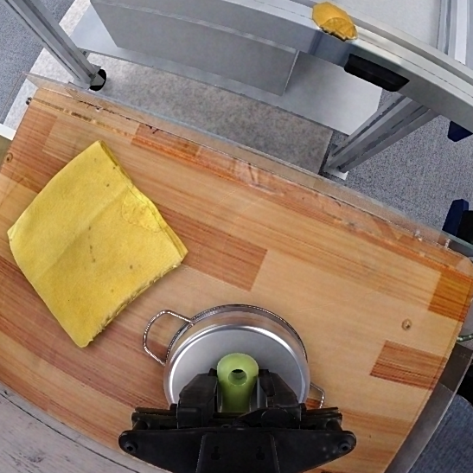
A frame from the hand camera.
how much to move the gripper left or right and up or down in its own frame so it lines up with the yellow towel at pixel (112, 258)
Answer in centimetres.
8.6 centimetres left, then 7.4 centimetres up
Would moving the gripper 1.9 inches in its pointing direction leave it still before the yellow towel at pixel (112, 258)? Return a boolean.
false
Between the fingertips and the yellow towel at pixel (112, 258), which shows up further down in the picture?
the fingertips
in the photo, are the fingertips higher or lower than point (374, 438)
higher
